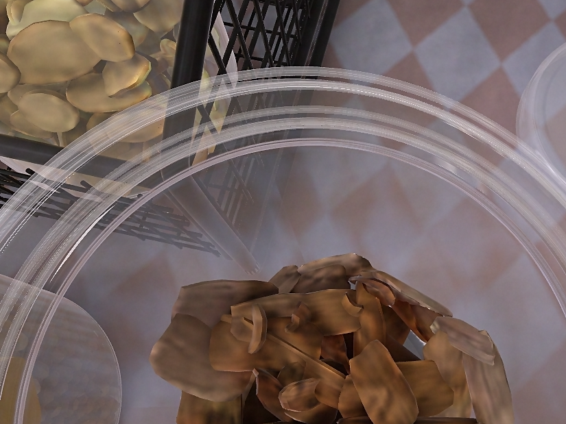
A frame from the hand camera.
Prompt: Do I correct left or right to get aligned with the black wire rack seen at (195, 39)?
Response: left

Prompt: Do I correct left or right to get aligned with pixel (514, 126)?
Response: right

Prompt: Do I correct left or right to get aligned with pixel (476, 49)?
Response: right

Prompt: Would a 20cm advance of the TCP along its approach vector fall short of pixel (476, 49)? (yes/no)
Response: no

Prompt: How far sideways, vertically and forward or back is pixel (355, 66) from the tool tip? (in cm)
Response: right: 0.6 / up: 3.8 / forward: 16.3

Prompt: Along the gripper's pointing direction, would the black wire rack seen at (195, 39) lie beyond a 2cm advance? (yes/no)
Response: yes

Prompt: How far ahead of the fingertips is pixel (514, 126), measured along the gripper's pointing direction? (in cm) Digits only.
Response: 14.4

